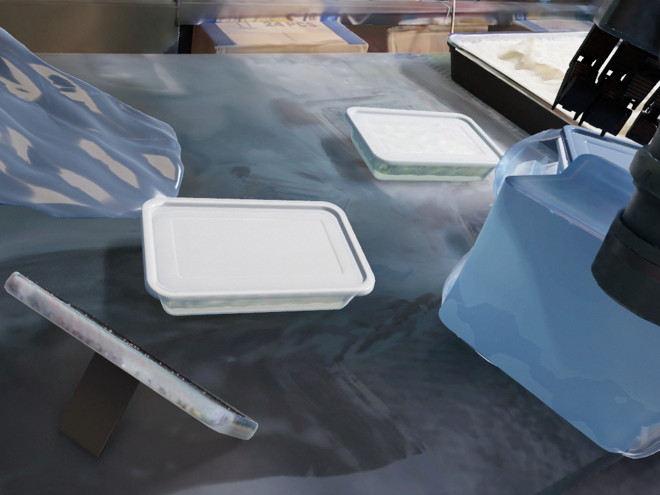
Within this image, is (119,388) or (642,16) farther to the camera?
(642,16)

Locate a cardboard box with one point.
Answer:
(251,31)

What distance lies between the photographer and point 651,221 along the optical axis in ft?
0.78

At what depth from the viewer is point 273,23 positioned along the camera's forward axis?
830 mm

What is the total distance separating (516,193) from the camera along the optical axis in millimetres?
351

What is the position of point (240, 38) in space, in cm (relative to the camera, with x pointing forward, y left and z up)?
(76.5, 11.3, 26.4)

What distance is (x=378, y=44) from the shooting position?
1.06m

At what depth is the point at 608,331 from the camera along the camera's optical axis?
0.35 metres

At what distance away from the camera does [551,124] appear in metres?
0.72

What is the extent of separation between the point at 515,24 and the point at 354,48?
0.43 metres

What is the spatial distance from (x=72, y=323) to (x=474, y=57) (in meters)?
0.64

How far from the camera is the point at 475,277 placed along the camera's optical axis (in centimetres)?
39.9

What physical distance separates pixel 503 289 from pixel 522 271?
2.2 cm

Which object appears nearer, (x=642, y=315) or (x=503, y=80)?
(x=642, y=315)

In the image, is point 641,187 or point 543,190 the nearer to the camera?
point 641,187

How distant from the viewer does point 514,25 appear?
3.653 feet

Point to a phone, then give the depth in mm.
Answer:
(91,418), 313 mm

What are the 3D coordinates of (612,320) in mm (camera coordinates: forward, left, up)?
(343, -160, -41)

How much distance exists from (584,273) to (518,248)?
1.60 inches
